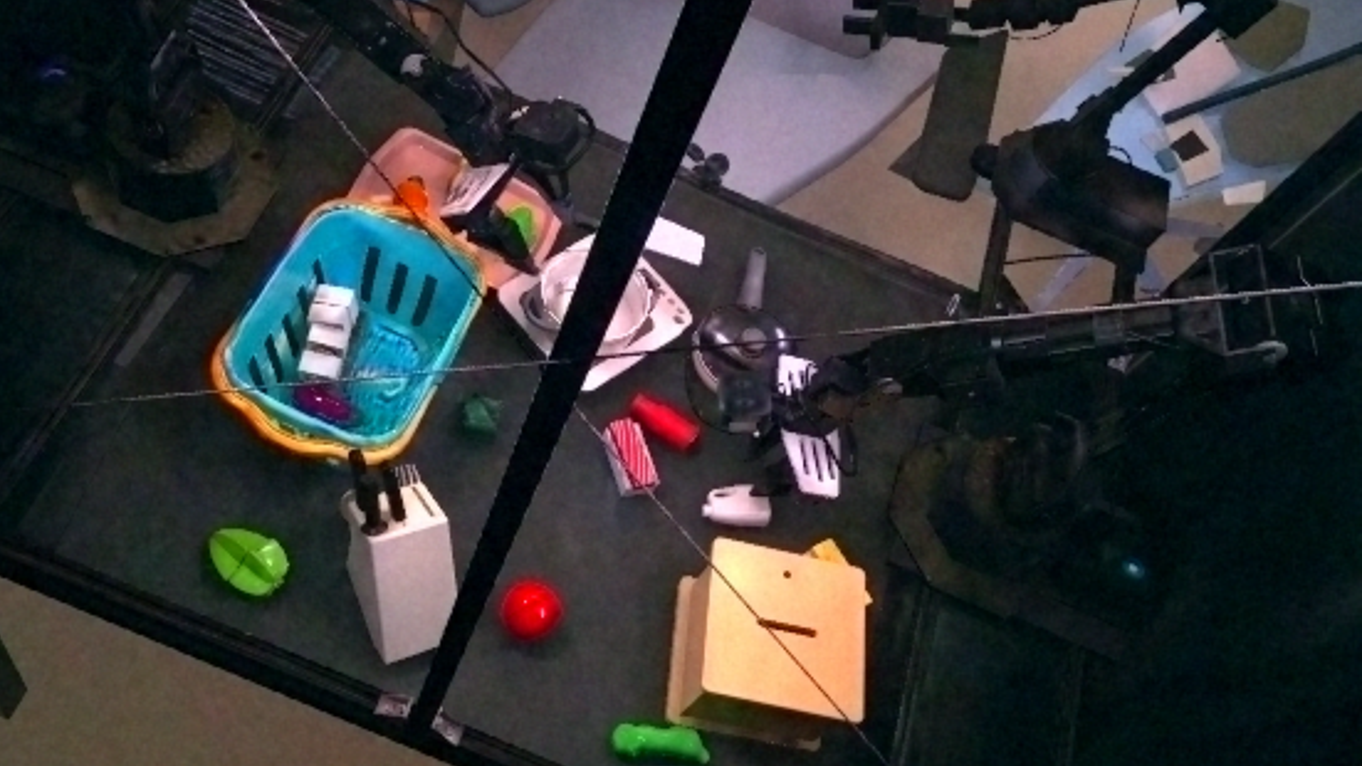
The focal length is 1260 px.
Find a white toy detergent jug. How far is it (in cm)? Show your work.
Pixel: (737, 505)
Edges: (704, 505), (768, 505)
Span in pixels = 768 - 704 = 64 px
True span ≈ 6.5 cm
Distance from the camera = focal length · true span / span in pixels = 1260 · 6.5 / 64 = 128.0 cm
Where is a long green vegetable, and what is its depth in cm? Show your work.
Pixel: (646, 742)
Edges: (613, 736), (701, 745)
Span in pixels = √((701 - 613)² + (745 - 736)²) = 88 px
True span ≈ 8.2 cm
Distance from the camera = focal length · true span / span in pixels = 1260 · 8.2 / 88 = 117.4 cm
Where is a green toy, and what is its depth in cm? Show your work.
Pixel: (263, 557)
Edges: (210, 549), (283, 573)
Span in pixels = √((283 - 210)² + (573 - 549)²) = 77 px
True span ≈ 7.1 cm
Distance from the camera = focal length · true span / span in pixels = 1260 · 7.1 / 77 = 116.2 cm
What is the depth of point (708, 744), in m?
1.182
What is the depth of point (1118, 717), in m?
1.203
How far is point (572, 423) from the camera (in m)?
1.321
